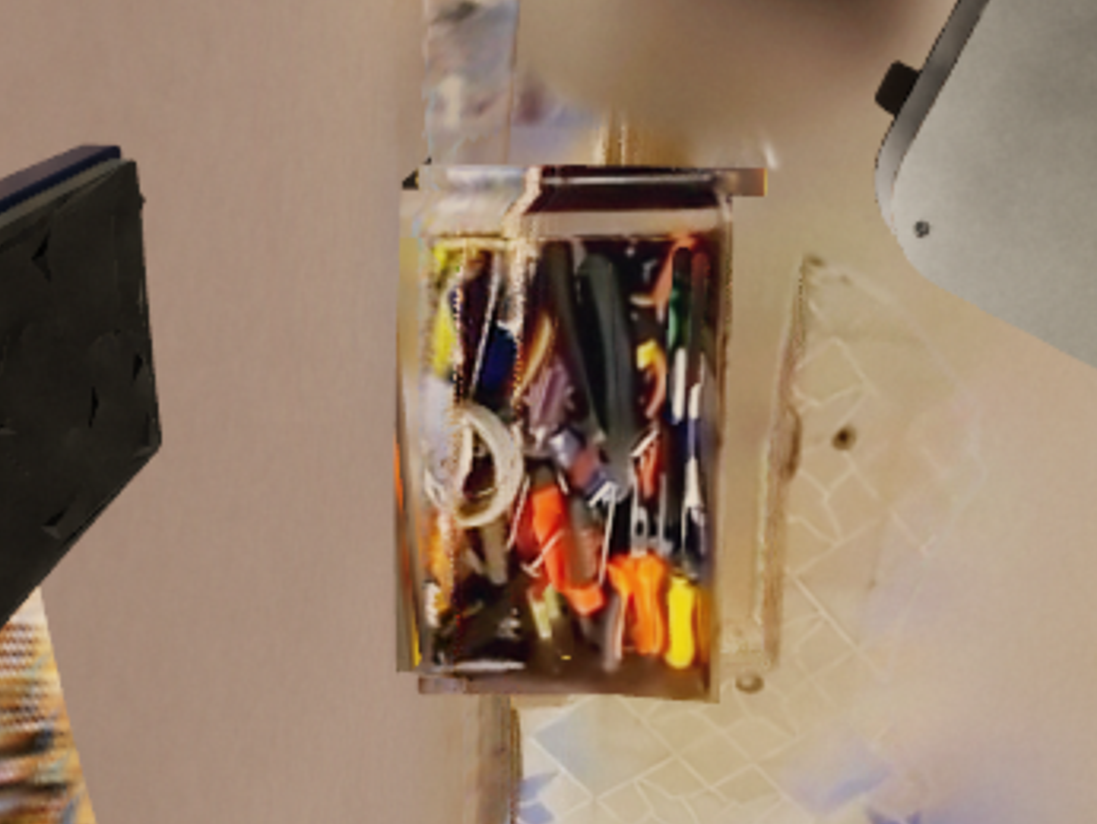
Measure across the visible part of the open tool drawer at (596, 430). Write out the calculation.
True span ≈ 23.9 cm
Edges: (396, 424), (729, 435)
Apparent span = sqrt((729 - 396)^2 + (435 - 424)^2) = 333 px
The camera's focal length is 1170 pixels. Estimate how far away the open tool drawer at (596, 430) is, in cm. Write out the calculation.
Distance = focal length * true span / apparent span = 1170 * 23.9 / 333 = 84.0 cm
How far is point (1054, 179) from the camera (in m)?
0.81
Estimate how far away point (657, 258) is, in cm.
77.3
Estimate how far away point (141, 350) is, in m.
0.09
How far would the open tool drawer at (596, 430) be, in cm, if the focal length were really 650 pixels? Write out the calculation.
Distance = focal length * true span / apparent span = 650 * 23.9 / 333 = 46.7 cm
